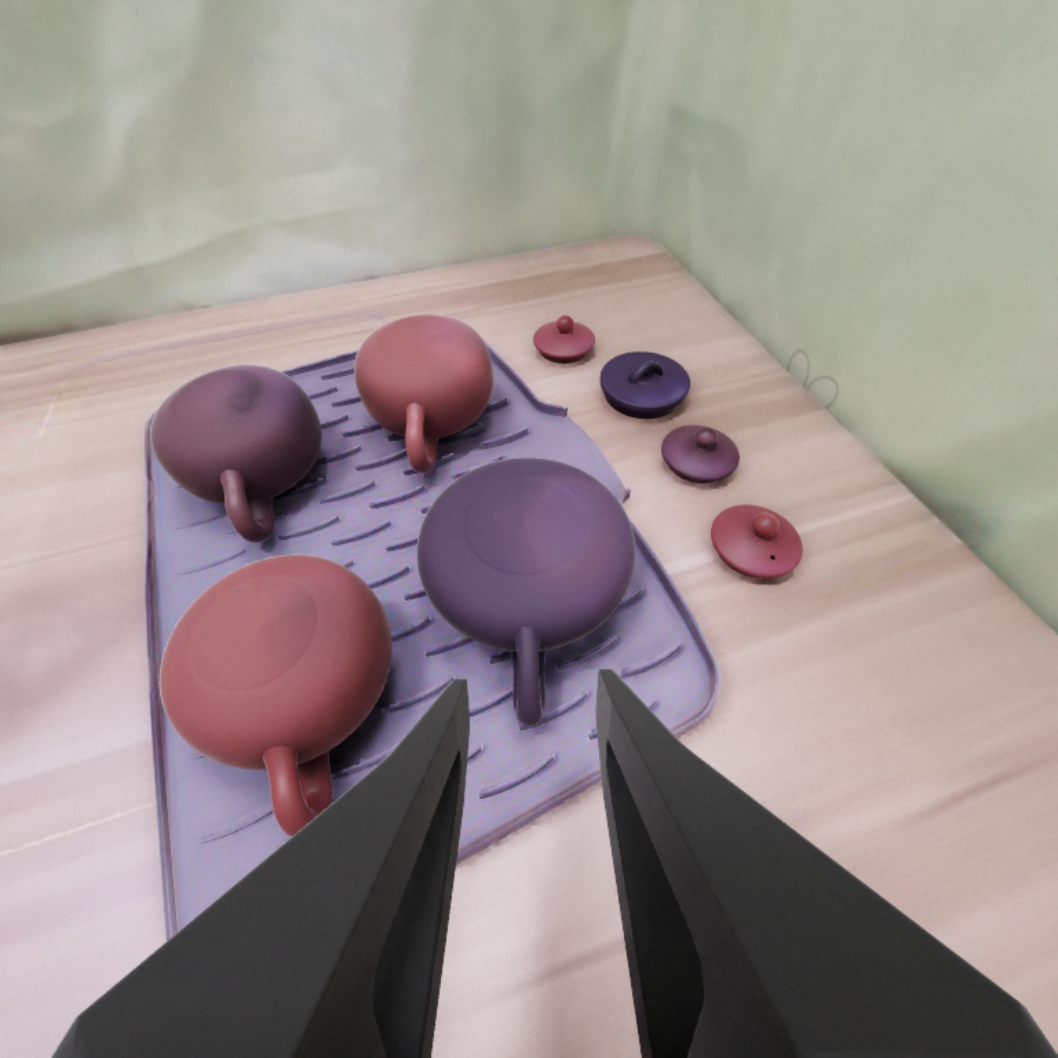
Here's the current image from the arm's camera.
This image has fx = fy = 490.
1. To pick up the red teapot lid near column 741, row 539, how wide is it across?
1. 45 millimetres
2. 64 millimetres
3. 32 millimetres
1
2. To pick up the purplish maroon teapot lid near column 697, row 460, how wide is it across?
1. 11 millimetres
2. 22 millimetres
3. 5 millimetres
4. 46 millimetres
4
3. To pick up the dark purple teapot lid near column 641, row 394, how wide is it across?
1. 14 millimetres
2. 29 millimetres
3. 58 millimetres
3
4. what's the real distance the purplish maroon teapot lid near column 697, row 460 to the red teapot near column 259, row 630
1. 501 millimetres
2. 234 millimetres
2
